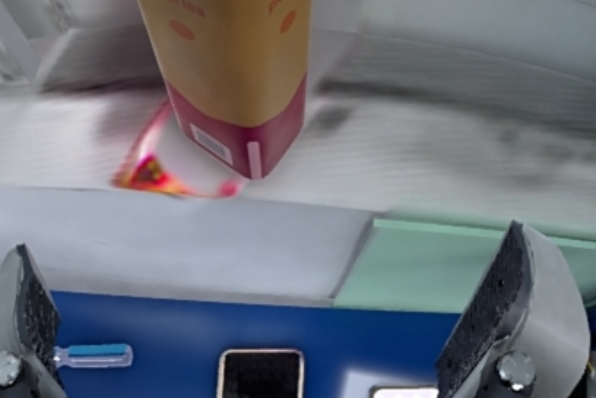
how far r the fingers from the surface at (181, 113)
Answer in m.
approx. 0.12 m
Let me know the depth of the phone seen at (256, 391). Answer in m.
approx. 0.43 m
Is the surface at (218, 59) less than 0.1 m away from the gripper tips or not? True or false?
true
I need the approach-axis distance from the fingertips to the surface at (300, 27). Answer in m.
approx. 0.09 m
Is my end effector aligned on the surface at (300, 27) inside 0.01 m? True or false?
false
